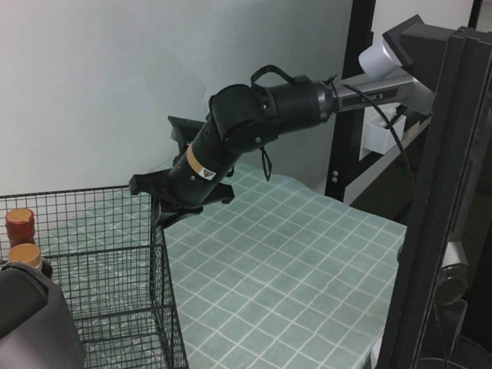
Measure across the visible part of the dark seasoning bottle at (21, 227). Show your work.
True span ~ 3.1 cm
Opposite edges: (6, 230), (34, 225)
Span in the image = sqrt((34 - 6)**2 + (230 - 225)**2) = 28 px
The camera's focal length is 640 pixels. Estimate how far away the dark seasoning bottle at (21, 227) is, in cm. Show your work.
Distance from the camera = focal length * true span / span in the image = 640 * 3.1 / 28 = 70.9 cm
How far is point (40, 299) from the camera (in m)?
0.448
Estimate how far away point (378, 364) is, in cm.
60.1
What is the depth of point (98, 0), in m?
1.120
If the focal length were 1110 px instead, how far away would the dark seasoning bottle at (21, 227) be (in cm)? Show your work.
Distance from the camera = focal length * true span / span in the image = 1110 * 3.1 / 28 = 122.9 cm
